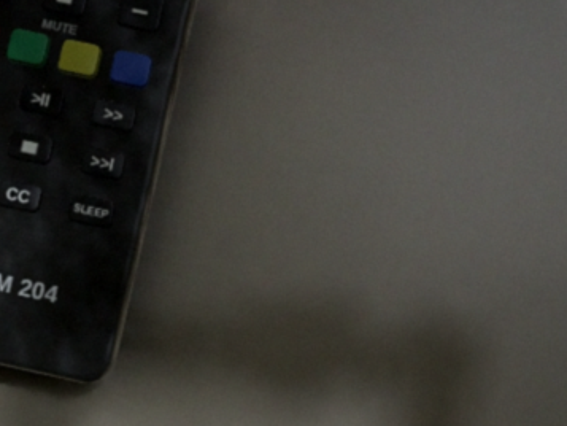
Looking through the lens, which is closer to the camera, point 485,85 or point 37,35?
point 37,35

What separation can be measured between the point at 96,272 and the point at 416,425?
6.9 centimetres

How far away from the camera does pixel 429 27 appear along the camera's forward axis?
0.609 ft

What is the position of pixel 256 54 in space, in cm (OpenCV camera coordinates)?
(-0.6, -3.2, 18.3)

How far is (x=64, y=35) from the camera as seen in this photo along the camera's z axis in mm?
164

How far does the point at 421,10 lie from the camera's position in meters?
0.186

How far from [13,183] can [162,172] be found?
3.1 centimetres

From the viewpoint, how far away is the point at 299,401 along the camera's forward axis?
6.81 inches

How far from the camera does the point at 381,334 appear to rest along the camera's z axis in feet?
0.576

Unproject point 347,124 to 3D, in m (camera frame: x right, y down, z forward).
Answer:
(0.013, -0.018, 0.182)

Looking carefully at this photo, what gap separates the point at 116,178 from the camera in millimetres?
160

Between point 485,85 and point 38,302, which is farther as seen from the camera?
point 485,85

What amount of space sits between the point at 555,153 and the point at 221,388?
0.081 metres

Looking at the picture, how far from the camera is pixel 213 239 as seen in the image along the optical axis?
6.97 inches

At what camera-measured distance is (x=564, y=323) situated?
0.178 m

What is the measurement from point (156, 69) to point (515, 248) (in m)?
0.078
